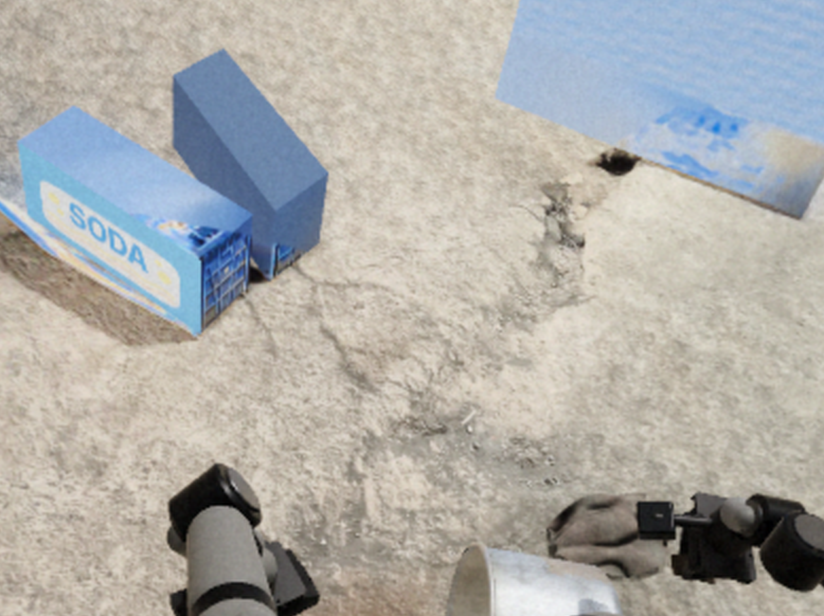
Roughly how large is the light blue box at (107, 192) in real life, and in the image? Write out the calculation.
Actual size ≈ 50.0 cm
Opposite edges: (25, 136), (245, 287)
Size in pixels = √((245 - 25)² + (287 - 136)²) = 267 px
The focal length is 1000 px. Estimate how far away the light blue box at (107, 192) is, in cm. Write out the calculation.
Depth = focal length × actual size / size in pixels = 1000 × 50.0 / 267 = 187.3 cm
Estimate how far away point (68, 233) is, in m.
1.918
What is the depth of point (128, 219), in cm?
175.5
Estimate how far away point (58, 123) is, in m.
1.914
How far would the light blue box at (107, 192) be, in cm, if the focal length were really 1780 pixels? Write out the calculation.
Depth = focal length × actual size / size in pixels = 1780 × 50.0 / 267 = 333.3 cm
